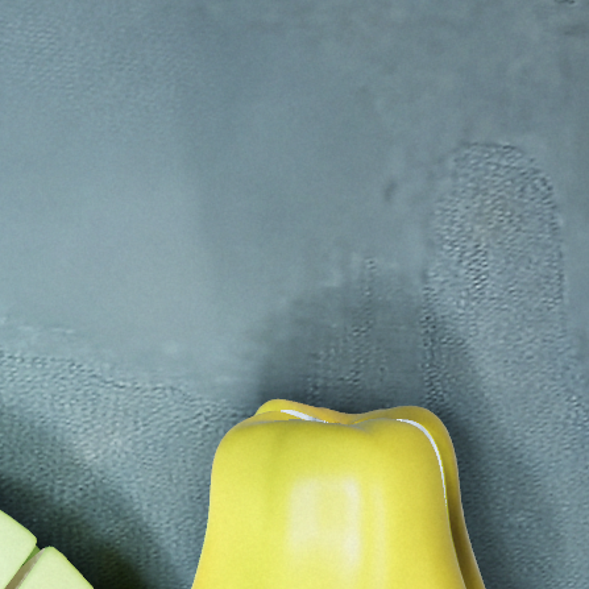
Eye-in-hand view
the spot at pixel (30, 504) depth value: 20.4 cm
the spot at pixel (215, 145) depth value: 18.9 cm
the spot at pixel (580, 530) depth value: 20.6 cm
the spot at pixel (86, 482) depth value: 20.3 cm
the spot at pixel (547, 195) depth value: 19.1 cm
the spot at pixel (494, 152) depth value: 19.0 cm
